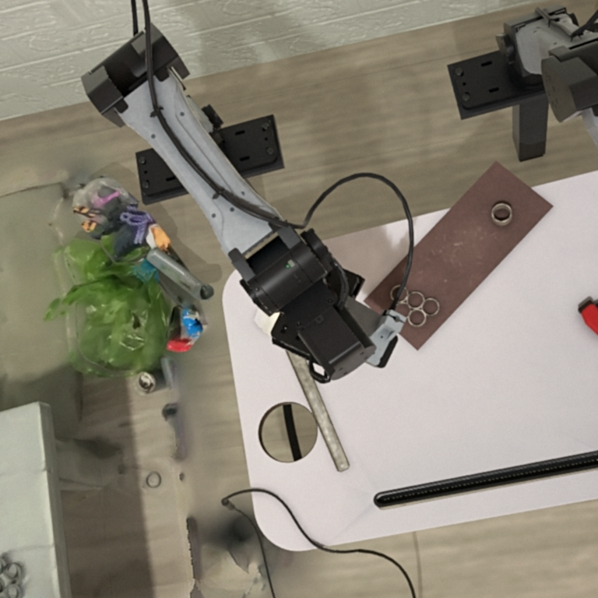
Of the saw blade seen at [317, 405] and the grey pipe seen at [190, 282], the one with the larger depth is the grey pipe.
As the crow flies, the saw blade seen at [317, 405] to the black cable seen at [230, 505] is 0.20 m.
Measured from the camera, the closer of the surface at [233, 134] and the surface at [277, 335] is the surface at [277, 335].
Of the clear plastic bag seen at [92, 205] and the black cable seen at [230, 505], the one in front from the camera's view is the black cable.
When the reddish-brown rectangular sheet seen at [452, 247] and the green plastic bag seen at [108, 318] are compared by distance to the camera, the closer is the reddish-brown rectangular sheet.
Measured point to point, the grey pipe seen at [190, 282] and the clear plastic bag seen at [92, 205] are 0.22 m apart.
